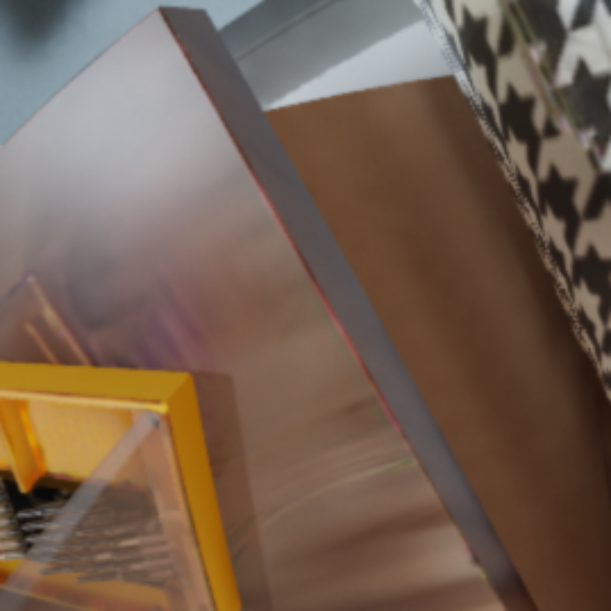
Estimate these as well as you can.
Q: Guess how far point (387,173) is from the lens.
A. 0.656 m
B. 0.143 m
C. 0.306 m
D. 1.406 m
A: C
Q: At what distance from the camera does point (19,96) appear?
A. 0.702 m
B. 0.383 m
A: A
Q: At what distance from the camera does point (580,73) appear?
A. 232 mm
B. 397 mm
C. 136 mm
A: A
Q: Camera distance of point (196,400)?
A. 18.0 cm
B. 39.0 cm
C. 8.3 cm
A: A
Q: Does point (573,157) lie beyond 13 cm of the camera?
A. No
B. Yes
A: B
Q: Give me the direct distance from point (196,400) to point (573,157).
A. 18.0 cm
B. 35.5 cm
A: A
